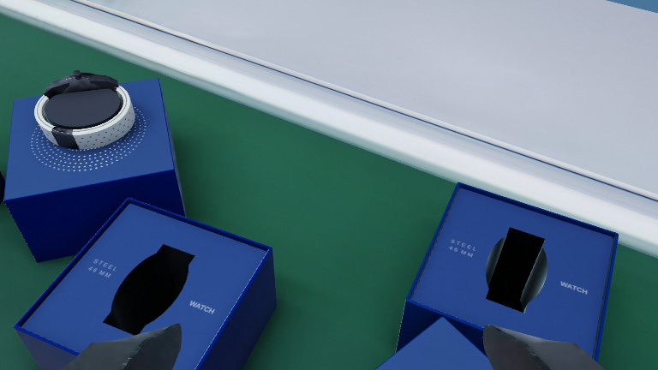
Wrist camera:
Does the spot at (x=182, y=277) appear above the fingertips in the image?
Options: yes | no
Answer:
yes
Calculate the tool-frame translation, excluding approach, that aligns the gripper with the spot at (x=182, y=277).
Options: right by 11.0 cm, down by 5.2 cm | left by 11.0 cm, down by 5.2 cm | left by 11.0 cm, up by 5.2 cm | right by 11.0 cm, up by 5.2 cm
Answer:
left by 11.0 cm, down by 5.2 cm
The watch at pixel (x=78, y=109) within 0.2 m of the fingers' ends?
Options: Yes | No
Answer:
No
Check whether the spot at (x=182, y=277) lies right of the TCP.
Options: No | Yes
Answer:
No
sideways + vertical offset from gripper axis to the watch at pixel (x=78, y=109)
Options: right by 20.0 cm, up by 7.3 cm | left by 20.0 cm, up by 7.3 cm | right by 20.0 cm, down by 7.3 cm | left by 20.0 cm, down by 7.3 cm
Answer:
left by 20.0 cm, up by 7.3 cm
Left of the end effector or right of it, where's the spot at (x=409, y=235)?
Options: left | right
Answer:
right
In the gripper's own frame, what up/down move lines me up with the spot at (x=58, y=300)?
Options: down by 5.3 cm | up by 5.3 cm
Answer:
down by 5.3 cm
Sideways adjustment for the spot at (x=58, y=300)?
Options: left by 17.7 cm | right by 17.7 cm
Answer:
left by 17.7 cm
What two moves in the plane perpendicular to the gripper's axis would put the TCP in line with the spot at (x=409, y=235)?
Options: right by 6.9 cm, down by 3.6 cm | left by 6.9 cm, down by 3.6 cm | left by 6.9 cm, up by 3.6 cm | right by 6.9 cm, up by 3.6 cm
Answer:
right by 6.9 cm, down by 3.6 cm
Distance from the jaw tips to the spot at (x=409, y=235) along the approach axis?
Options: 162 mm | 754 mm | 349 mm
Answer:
349 mm
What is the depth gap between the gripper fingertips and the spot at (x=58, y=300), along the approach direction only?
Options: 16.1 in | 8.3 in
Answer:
8.3 in
